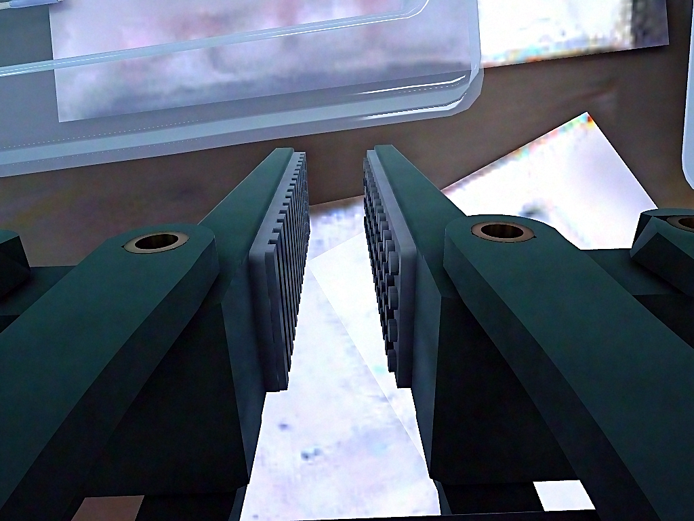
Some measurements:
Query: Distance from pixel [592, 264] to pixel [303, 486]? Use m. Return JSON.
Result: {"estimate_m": 0.158}
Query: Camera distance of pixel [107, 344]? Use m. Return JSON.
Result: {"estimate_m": 0.029}
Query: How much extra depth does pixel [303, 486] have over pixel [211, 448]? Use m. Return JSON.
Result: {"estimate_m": 0.118}
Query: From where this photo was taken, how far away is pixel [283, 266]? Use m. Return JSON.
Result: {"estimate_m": 0.067}
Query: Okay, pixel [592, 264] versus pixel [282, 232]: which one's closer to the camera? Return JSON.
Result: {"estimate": "pixel [592, 264]"}
